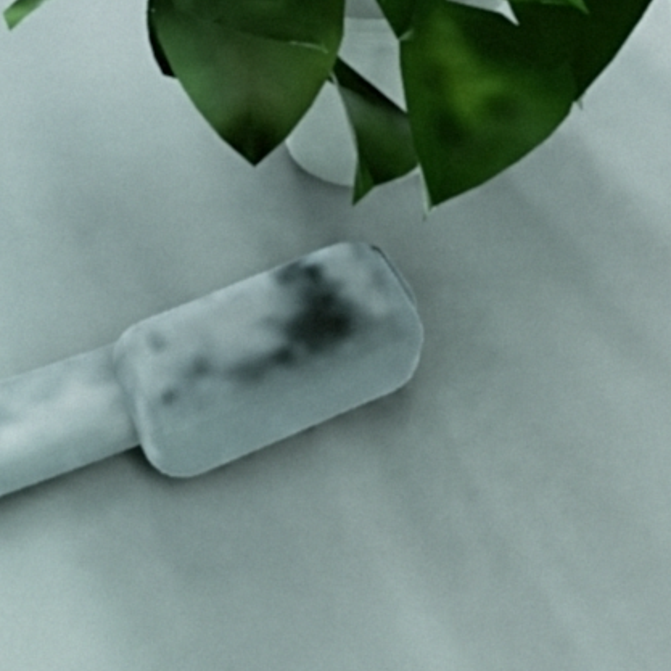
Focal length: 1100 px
### Guess how far point x=557, y=330 is from the lens. (in centimetres) Number only.
42.1

### what is distance of point x=370, y=636 to the camera
(in centimetres) Number only.
34.0

### What distance separates point x=193, y=382 from the camera (centimetres)? Number only.
35.4

### Ranking point x=148, y=68 and point x=509, y=641 by distance from the camera, which comes out farther?
point x=148, y=68

